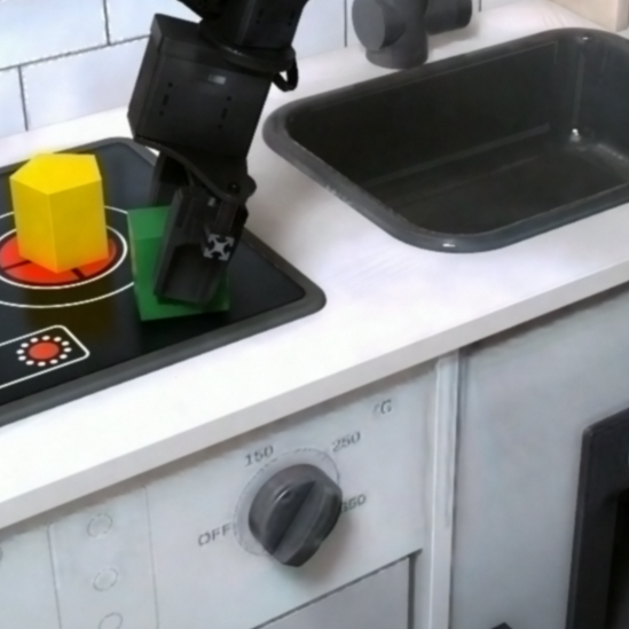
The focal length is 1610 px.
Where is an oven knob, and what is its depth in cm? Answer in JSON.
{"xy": [297, 518], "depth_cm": 66.7}
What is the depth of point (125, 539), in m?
0.63
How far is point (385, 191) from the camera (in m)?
0.89
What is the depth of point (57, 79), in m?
0.82
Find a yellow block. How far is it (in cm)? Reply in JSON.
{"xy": [76, 234], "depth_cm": 69.7}
